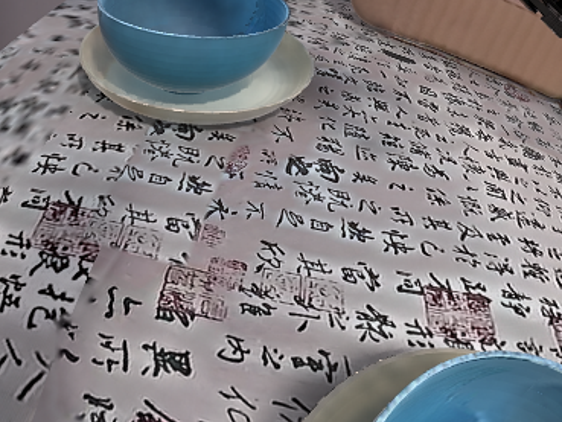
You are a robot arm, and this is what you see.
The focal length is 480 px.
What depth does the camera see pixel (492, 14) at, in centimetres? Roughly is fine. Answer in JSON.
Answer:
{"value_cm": 50}
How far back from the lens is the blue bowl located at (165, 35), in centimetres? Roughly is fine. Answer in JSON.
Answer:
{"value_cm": 29}
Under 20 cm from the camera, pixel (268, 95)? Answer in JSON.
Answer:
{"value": false}
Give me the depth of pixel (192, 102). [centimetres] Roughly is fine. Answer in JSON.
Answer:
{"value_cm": 37}
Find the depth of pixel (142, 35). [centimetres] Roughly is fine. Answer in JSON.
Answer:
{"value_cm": 30}
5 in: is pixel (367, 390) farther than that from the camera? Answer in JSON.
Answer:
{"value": true}
